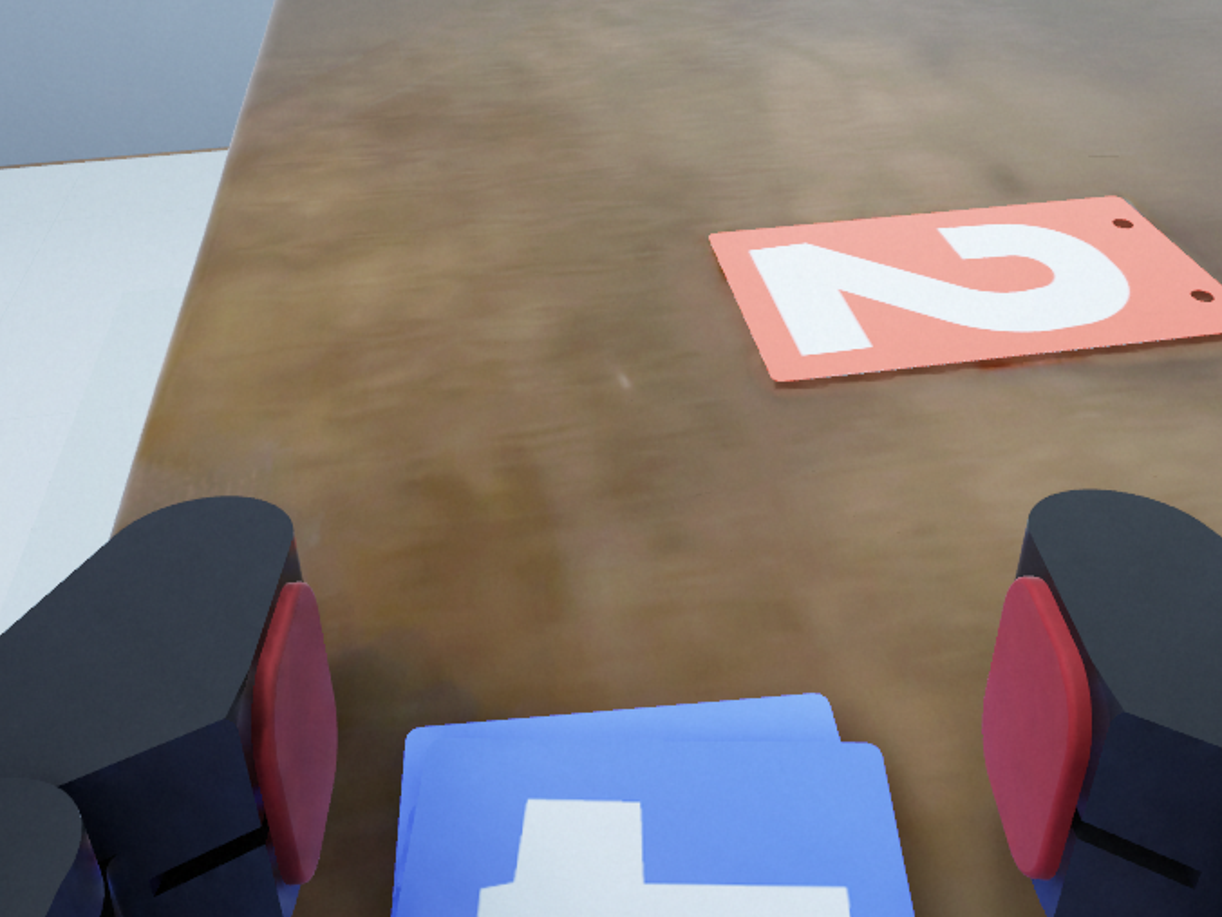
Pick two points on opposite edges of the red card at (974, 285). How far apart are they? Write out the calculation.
Real size ~ 14.0 cm
Edges: (739, 308), (1198, 265)
Size in the image = sqrt((1198 - 739)**2 + (308 - 265)**2) = 461 px
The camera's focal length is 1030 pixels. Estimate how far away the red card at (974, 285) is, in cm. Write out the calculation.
Distance = focal length * real size / size in the image = 1030 * 14.0 / 461 = 31.3 cm
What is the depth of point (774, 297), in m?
0.297
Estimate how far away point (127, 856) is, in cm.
11.0
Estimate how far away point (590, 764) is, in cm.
17.6
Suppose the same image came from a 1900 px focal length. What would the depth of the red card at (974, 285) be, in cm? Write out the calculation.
Distance = focal length * real size / size in the image = 1900 * 14.0 / 461 = 57.7 cm
